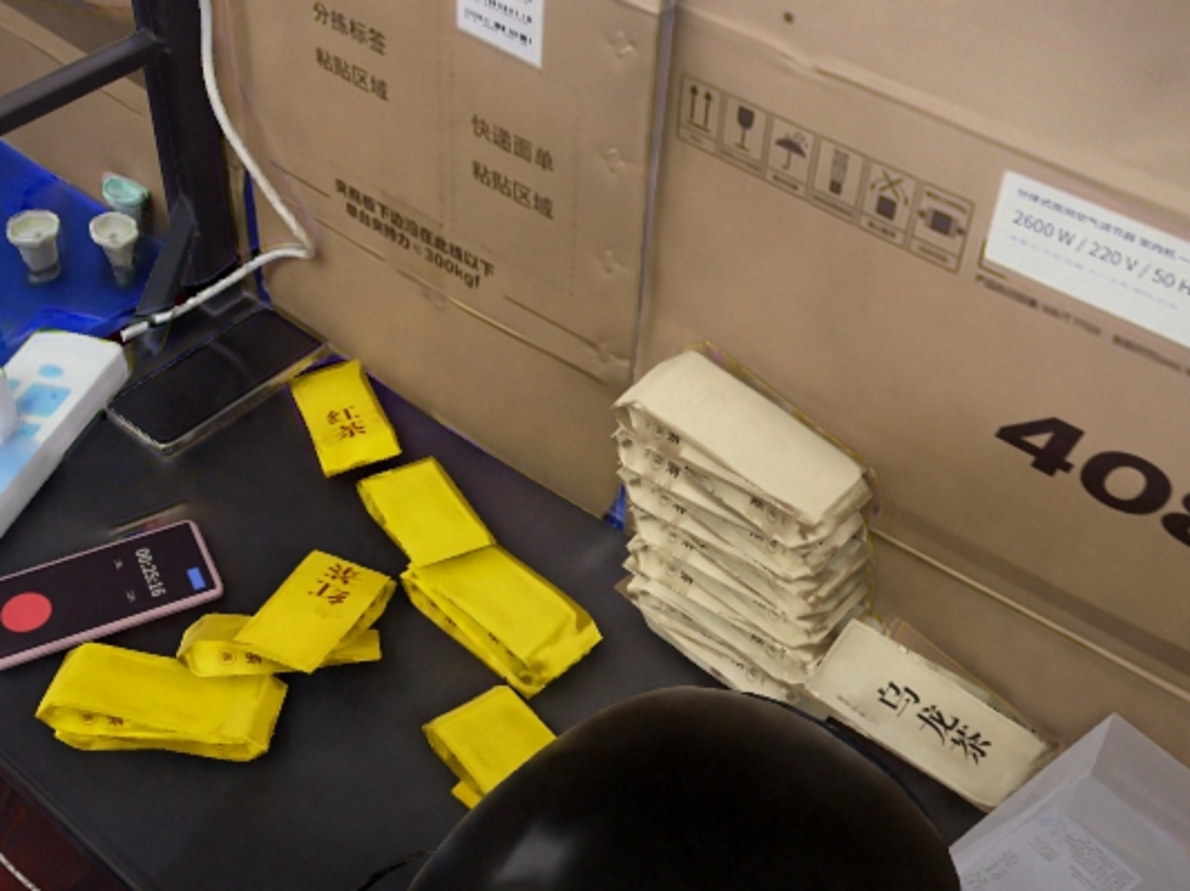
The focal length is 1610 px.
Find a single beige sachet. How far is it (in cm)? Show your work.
Position in the image: (941, 709)
Edge pixels: (906, 761), (959, 676)
Apparent span = √((959 − 906)² + (761 − 676)²) = 100 px
True span ≈ 5.9 cm
Distance from the camera = focal length × true span ÷ apparent span = 1610 × 5.9 ÷ 100 = 95.0 cm
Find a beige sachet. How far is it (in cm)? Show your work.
Position in the image: (746, 677)
Edge pixels: (614, 585), (798, 700)
Apparent span = √((798 − 614)² + (700 − 585)²) = 217 px
True span ≈ 14.0 cm
Distance from the camera = focal length × true span ÷ apparent span = 1610 × 14.0 ÷ 217 = 103.9 cm
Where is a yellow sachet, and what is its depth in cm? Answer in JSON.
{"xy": [293, 615], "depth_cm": 101.7}
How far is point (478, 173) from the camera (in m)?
1.019
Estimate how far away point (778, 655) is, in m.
0.975
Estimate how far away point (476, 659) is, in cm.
103.9
